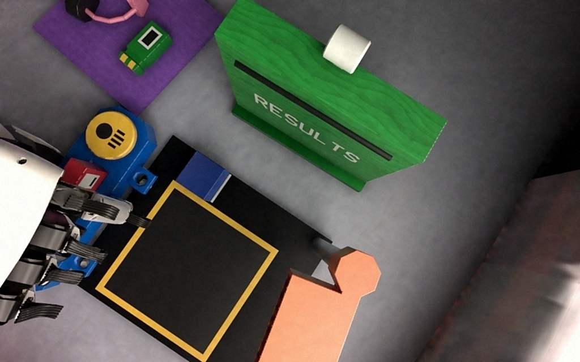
Operator: What's the spatial distance between the blue block at (196, 179) and the green block at (139, 56)? Tell me briefly.
Robot: Close to 4.8 in.
Operator: i need the depth for the spot at pixel (3, 166)
Tell me briefly.
Robot: 6.2 in, roughly.
Operator: Say whether the blue block at (196, 179) is located less than 5 in from the camera that shot this.
Robot: No
Operator: How far back from the lens is the black goggles at (84, 15)? Tell me briefly.
Robot: The camera is 11.6 in from the black goggles at (84, 15).
